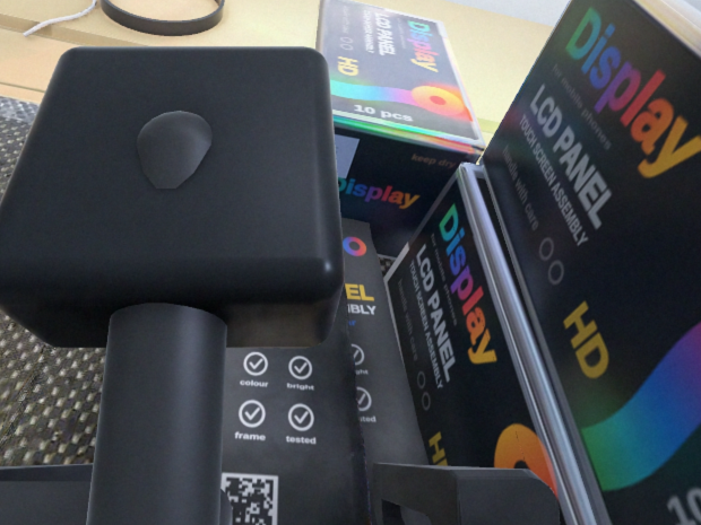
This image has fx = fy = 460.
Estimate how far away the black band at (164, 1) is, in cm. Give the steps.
Actual size ~ 13.6 cm
Endpoints: (99, 1), (224, 1)
Size in pixels = 224 - 99 = 125 px
Depth = focal length * actual size / size in pixels = 460 * 13.6 / 125 = 50.0 cm
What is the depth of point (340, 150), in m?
0.259
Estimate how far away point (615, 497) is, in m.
0.123
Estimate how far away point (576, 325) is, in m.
0.149
